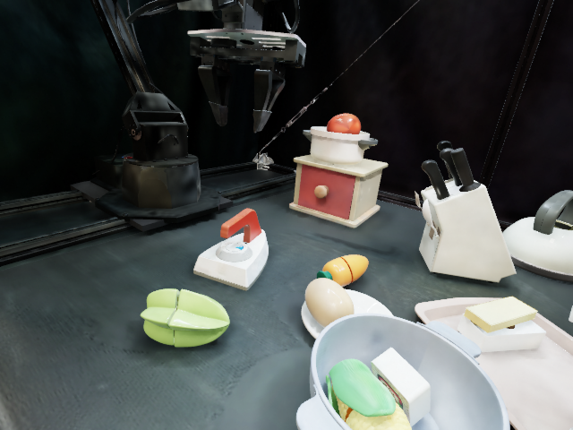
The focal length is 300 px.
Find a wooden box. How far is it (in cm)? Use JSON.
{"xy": [360, 190], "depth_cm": 56.0}
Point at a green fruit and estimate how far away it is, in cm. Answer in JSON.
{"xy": [189, 321], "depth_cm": 25.8}
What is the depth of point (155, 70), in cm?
66.3
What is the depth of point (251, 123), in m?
0.894
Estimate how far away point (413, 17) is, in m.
0.640
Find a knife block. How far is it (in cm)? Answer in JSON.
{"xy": [466, 242], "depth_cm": 40.8}
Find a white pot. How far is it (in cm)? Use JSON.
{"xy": [346, 144], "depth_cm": 55.3}
